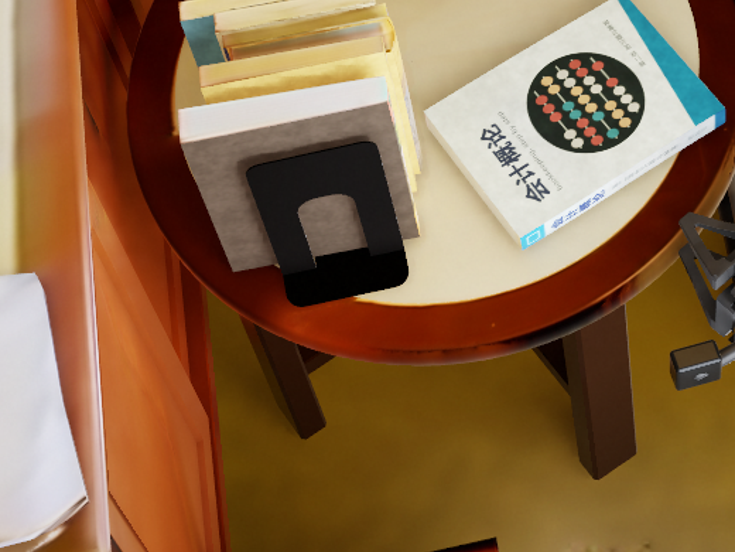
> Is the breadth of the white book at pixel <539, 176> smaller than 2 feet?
yes
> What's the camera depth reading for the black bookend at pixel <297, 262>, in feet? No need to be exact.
I'd estimate 7 feet.
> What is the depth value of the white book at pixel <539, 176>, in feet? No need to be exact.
It's roughly 7 feet from the lens.
